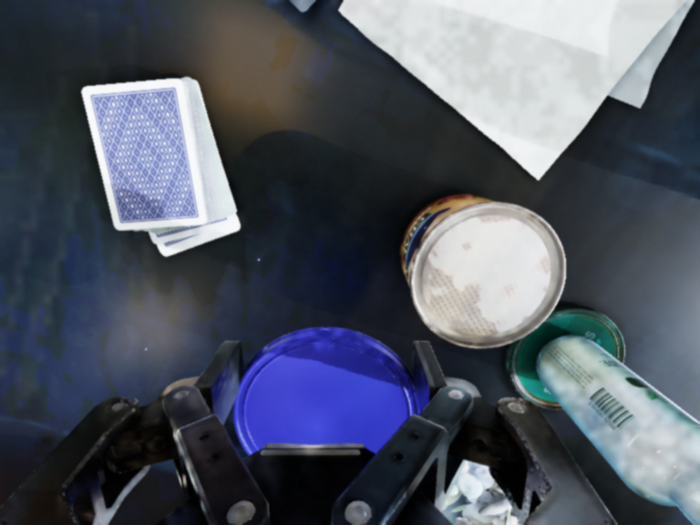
width of the cylindrical container near (415, 256)?
Answer:
9.5 centimetres
From the camera's point of view, is the bottle near (631, 421) or the paper towel near (644, 71) farther away?
Answer:
the paper towel
